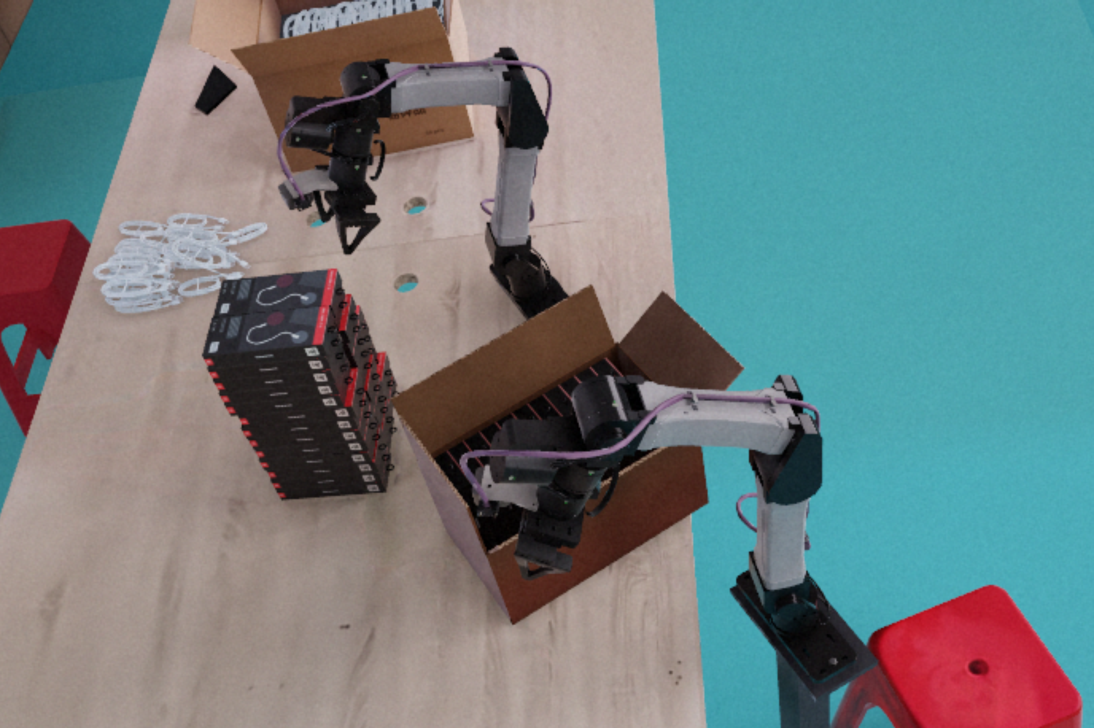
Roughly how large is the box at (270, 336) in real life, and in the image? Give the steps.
Physical size: about 19.4 cm
Opposite edges: (205, 343), (336, 330)
Apparent size = sqrt((336 - 205)^2 + (343 - 330)^2) = 132 px
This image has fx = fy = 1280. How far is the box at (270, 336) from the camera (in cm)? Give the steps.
Depth = focal length * physical size / apparent size = 1280 * 19.4 / 132 = 188.1 cm
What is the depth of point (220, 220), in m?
2.58
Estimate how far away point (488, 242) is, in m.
2.16
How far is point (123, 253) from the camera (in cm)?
252.3
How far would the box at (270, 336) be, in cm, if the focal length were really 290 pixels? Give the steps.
Depth = focal length * physical size / apparent size = 290 * 19.4 / 132 = 42.6 cm
